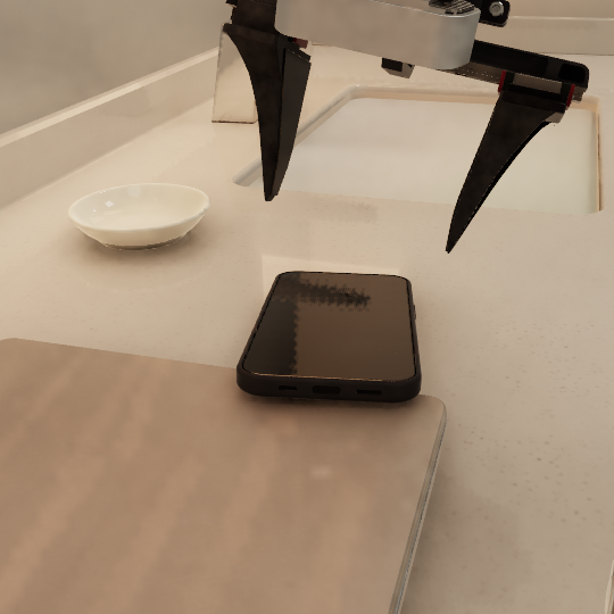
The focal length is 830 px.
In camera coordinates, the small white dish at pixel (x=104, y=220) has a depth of 0.610 m.
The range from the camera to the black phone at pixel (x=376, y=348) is 0.386 m.
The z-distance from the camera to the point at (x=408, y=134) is 0.906 m.
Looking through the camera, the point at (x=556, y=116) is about 0.361 m away.
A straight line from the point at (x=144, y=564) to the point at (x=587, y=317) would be 0.302 m long.
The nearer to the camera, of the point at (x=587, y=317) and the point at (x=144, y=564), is the point at (x=144, y=564).
